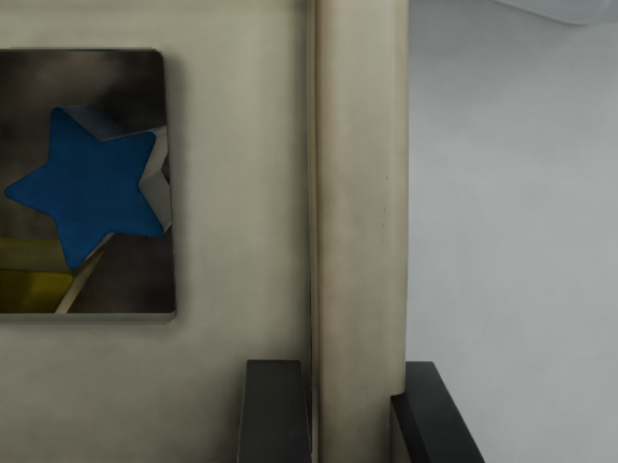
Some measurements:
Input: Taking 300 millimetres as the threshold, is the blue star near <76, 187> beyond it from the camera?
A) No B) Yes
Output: A
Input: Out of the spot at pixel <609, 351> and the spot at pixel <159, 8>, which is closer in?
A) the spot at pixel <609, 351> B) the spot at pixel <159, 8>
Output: B
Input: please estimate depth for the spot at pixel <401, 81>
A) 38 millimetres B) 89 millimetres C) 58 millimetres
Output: B
